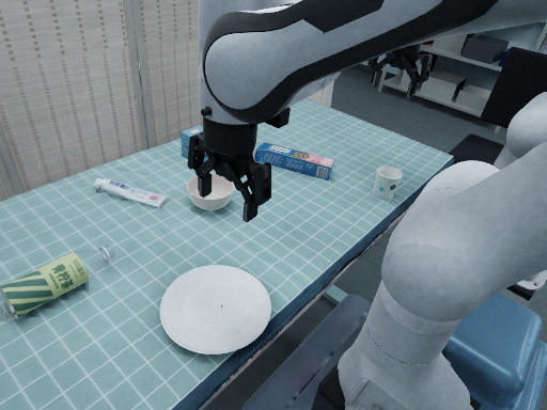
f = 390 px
Q1. Camera-to-white toothpaste tube at (x=136, y=193) range? (Unit: centimeters)
A1. 99.4 centimetres.

Q2. How far apart, point to point, are the surface at (x=9, y=289) and the white plate at (x=208, y=314)? (Unit: centimeters)
A2. 33.9 centimetres.

Q3. Does the white plate at (x=208, y=314) or the white paper cup at (x=387, y=183) sit farther from the camera?
A3. The white paper cup.

Q4. If I'm looking through this camera, how far away is the surface at (x=500, y=248)? (Unit: centimeters)
A4. 35.2 centimetres.

